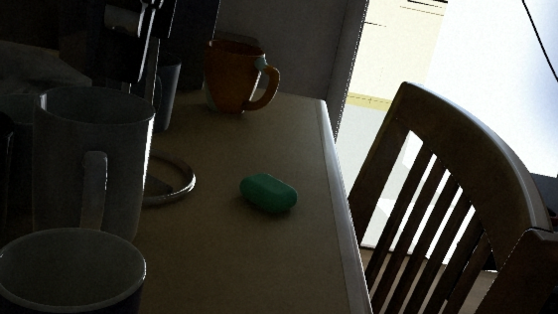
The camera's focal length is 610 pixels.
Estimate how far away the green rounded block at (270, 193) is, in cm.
64.2
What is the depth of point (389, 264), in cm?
82.4
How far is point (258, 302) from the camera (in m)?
0.488
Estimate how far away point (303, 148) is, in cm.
82.5
